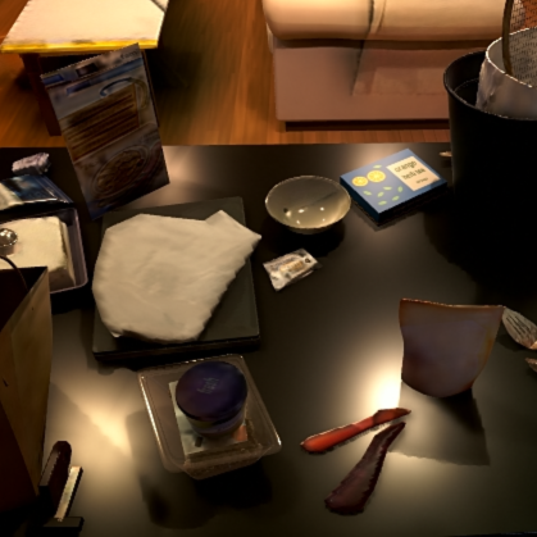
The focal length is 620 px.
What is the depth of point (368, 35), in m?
2.57
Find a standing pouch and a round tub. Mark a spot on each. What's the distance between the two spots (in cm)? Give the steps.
Standing pouch: at (451, 363), depth ≈ 91.6 cm
Round tub: at (231, 424), depth ≈ 83.3 cm
Difference across the image ≈ 31.8 cm
Depth difference = 91.6 − 83.3 = 8.3 cm
Straight-line distance = √(difference across the image² + depth difference²) = √(31.8² + 8.3²) = 32.9 cm
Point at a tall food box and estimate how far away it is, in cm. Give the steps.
Location: (99, 145)
Edges: (66, 147), (154, 116)
Size in pixels = √((154 − 66)² + (147 − 116)²) = 93 px
Physical size ≈ 18.2 cm
Distance = focal length × physical size ÷ size in pixels = 620 × 18.2 ÷ 93 = 121.3 cm
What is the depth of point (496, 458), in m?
0.91
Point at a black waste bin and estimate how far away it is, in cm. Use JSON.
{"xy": [499, 163], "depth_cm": 117.6}
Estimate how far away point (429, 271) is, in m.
1.19
